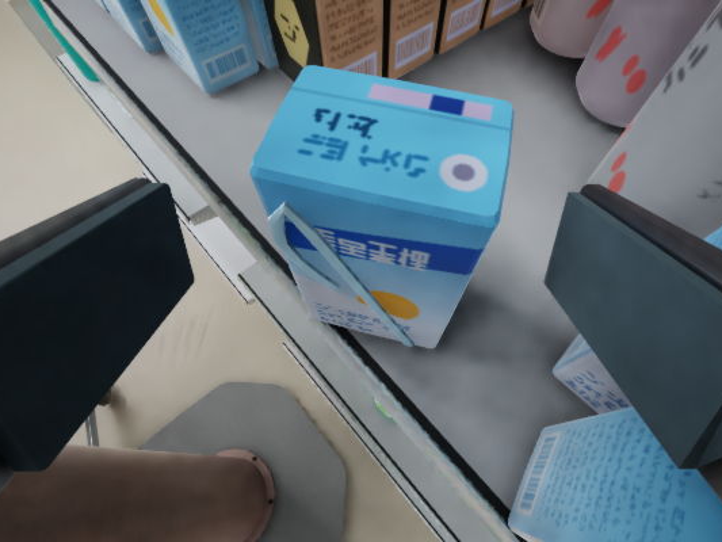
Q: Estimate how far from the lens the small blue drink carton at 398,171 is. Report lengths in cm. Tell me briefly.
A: 7.4 centimeters from the camera.
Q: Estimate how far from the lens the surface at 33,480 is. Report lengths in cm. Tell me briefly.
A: 30.8 centimeters from the camera.
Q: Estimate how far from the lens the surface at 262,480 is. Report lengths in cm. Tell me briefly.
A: 86.2 centimeters from the camera.
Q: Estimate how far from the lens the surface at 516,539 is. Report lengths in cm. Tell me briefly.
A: 11.7 centimeters from the camera.
